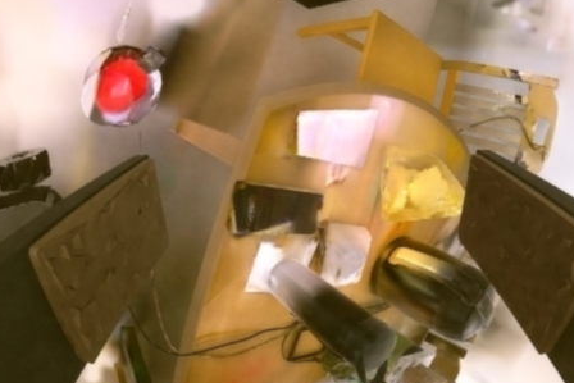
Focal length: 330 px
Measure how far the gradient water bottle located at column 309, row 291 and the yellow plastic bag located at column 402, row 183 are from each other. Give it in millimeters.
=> 217
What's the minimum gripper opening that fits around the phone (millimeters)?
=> 72
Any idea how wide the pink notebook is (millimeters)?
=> 80
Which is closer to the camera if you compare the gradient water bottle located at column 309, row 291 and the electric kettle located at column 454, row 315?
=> gradient water bottle
